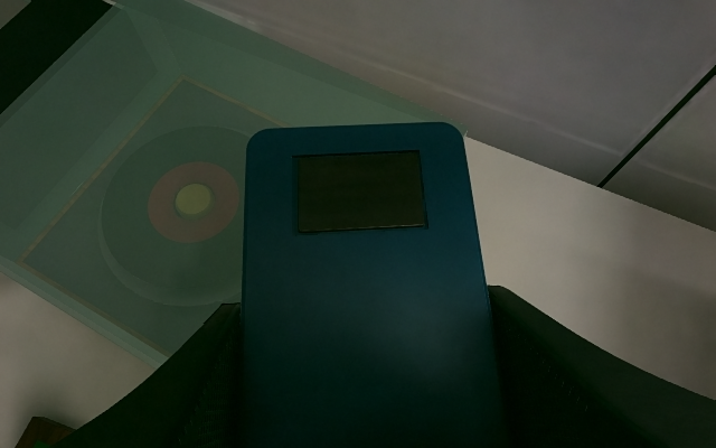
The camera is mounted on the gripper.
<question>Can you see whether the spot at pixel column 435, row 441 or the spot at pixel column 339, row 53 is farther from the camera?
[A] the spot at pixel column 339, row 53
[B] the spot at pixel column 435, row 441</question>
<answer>A</answer>
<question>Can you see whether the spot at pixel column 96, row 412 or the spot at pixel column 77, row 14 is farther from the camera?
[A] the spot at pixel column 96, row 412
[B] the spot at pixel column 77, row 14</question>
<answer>B</answer>
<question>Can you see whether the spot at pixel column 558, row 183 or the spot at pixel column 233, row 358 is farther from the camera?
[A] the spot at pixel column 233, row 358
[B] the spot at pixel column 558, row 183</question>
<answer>B</answer>
